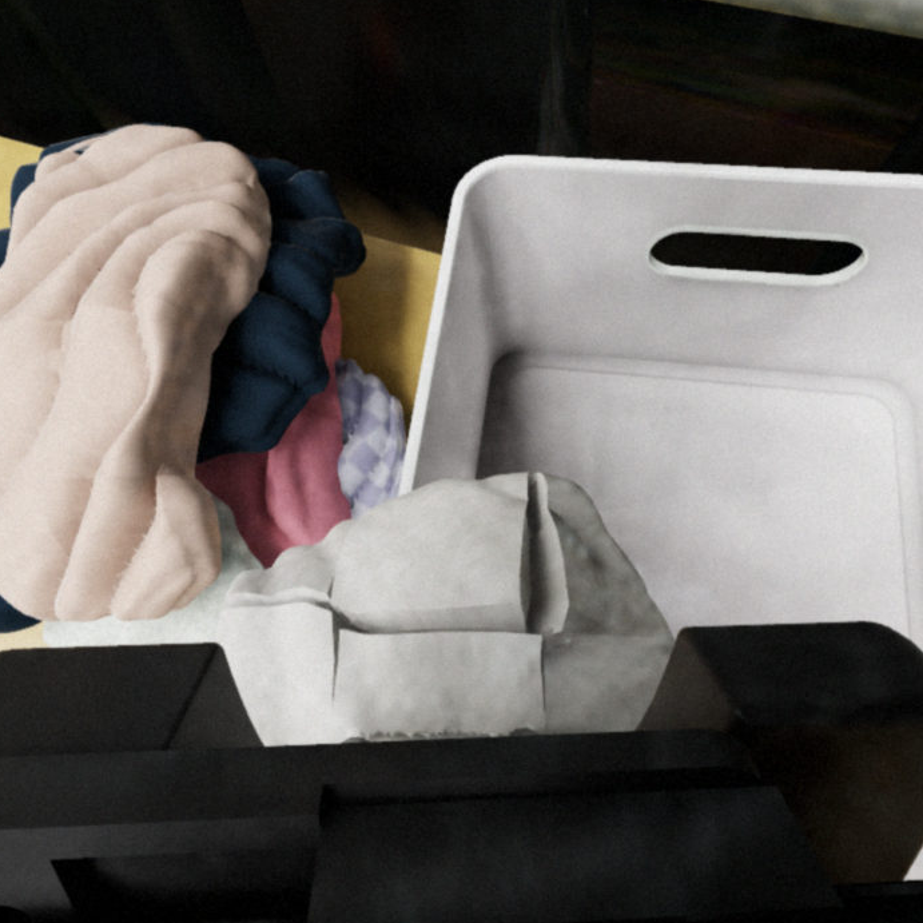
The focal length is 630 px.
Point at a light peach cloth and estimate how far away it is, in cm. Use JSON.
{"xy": [120, 287], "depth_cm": 27.0}
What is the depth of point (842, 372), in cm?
40.0
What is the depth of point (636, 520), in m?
0.385
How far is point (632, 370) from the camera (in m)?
0.418
